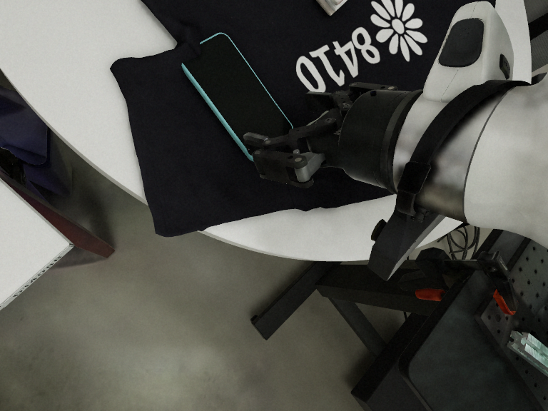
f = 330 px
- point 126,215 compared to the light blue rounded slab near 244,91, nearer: The light blue rounded slab near 244,91
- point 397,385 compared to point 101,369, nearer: Point 101,369
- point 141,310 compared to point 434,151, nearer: Point 434,151
